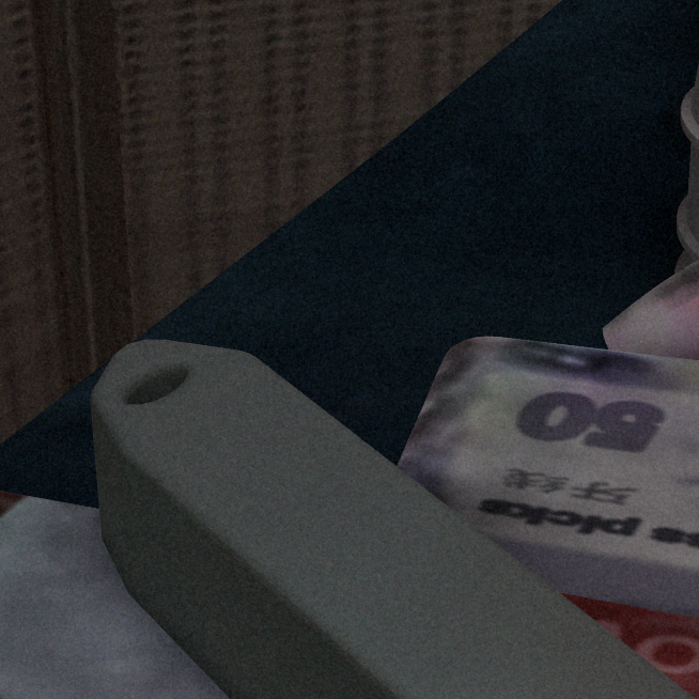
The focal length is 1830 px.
viewer distance to the surface at 70,647: 20.6cm
range to the surface at 424,618: 17.5cm
viewer distance to the surface at 171,142: 136.6cm
